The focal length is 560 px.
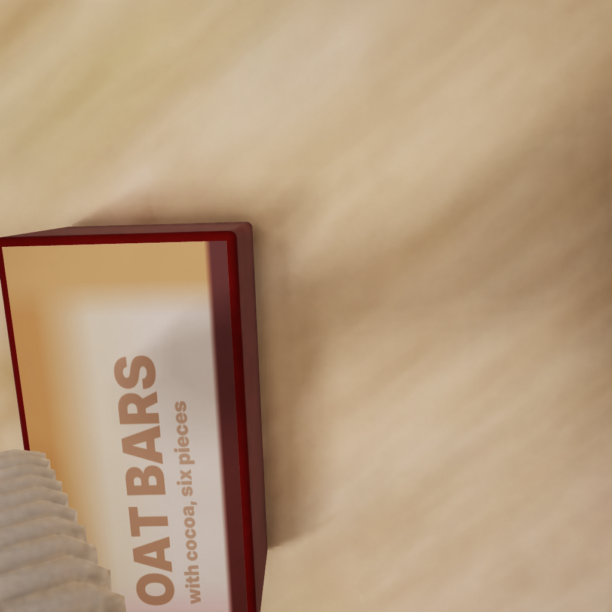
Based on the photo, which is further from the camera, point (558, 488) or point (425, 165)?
point (558, 488)

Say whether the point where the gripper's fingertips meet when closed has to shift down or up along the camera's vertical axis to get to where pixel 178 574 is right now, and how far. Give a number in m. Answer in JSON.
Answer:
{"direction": "down", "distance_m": 0.037}

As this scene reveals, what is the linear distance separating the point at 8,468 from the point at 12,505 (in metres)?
0.016

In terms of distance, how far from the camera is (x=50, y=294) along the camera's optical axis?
0.141 m

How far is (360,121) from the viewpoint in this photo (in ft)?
0.566

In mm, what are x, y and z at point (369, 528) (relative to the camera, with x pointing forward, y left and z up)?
(201, -23, -80)

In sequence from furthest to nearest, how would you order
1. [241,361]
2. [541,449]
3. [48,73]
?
1. [541,449]
2. [48,73]
3. [241,361]

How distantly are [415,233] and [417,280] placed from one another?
0.015 metres

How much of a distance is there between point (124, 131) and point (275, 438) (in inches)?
4.40

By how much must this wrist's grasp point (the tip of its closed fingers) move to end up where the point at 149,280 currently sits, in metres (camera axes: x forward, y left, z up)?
(0.028, 0.046, 0.045)

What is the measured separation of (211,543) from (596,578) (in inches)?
5.70

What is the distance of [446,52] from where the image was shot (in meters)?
0.168

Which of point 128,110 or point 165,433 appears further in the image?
point 128,110

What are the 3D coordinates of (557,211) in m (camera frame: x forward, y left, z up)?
(0.178, -0.080, 0.030)

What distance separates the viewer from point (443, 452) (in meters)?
0.195

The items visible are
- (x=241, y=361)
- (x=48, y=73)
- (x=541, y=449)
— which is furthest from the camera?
(x=541, y=449)

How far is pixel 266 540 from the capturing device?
199 mm

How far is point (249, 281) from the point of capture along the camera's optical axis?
165mm

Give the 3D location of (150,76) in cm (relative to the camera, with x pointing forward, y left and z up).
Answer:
(17.0, 4.7, 7.0)

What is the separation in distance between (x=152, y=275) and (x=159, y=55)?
7.4cm

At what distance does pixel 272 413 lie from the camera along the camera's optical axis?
19.2cm

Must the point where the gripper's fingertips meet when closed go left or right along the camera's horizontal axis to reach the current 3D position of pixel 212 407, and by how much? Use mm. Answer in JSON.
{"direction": "left", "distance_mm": 31}

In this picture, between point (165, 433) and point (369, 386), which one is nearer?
point (165, 433)

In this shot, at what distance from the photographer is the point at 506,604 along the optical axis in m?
0.207

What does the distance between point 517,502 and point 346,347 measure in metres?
0.084

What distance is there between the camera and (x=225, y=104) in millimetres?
172

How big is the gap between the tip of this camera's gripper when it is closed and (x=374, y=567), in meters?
0.109
